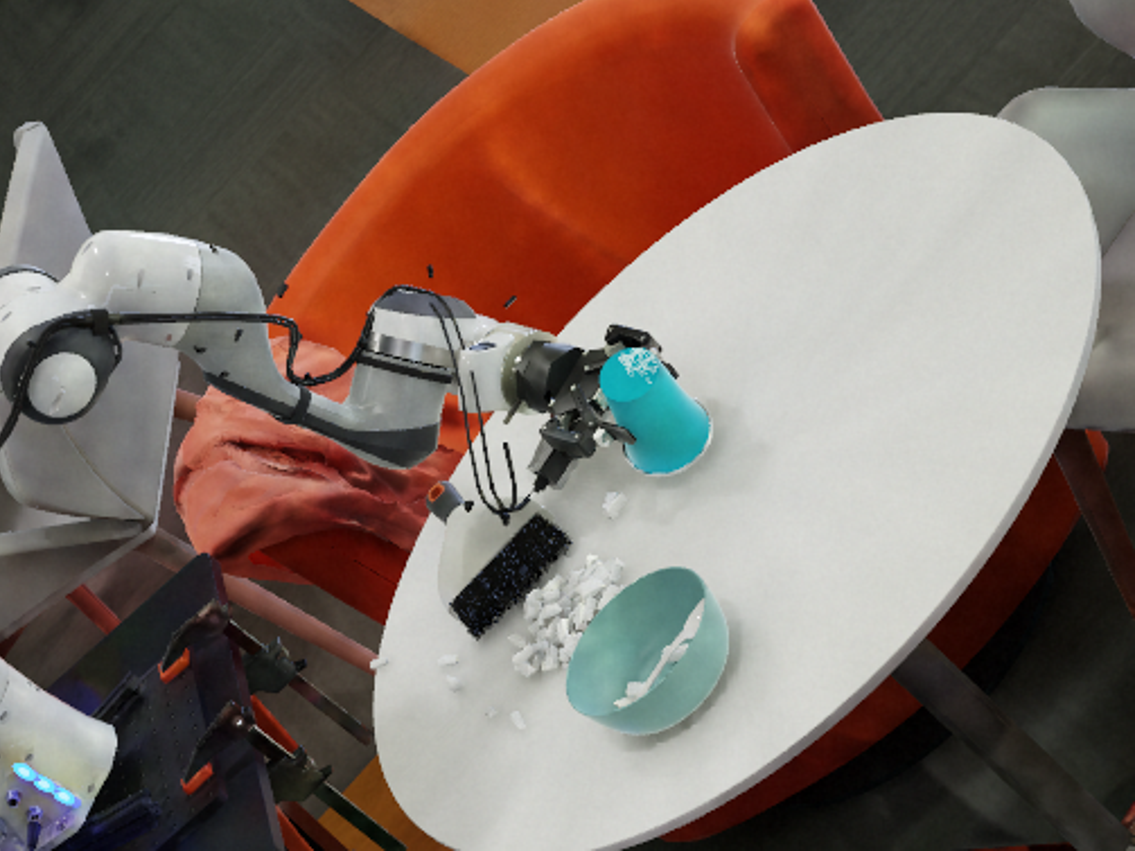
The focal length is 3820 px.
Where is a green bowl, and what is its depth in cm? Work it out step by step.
Location: (639, 624)
Edge pixels: (589, 718), (712, 594)
Size in the image = √((712 - 589)² + (718 - 594)²) = 175 px
True size ≈ 16.1 cm
Distance from the camera = focal length · true size / size in the image = 3820 · 16.1 / 175 = 351.4 cm
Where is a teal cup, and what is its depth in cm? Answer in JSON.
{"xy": [662, 414], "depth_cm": 372.7}
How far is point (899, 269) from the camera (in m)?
3.765
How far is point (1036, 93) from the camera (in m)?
4.140
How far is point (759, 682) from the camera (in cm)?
348.0
